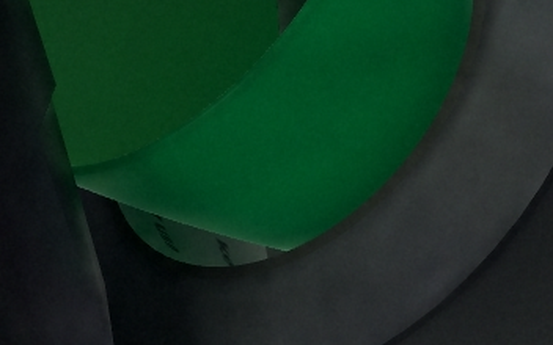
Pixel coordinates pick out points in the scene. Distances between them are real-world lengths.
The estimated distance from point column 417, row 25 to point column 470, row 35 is 11 mm.
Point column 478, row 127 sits 120 mm from the camera.
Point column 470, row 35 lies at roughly 127 mm from the camera.
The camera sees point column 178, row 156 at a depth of 113 mm.
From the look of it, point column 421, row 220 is 119 mm from the camera.
